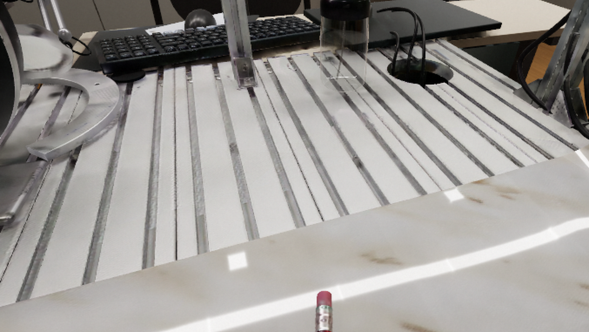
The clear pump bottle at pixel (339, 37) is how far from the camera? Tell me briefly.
The depth is 44.2 centimetres.

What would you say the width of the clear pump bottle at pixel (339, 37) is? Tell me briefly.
I'd say 6.2 centimetres.

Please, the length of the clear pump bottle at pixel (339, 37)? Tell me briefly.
My estimate is 9.0 centimetres.

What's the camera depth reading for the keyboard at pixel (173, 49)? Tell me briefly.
It's about 55.2 centimetres away.

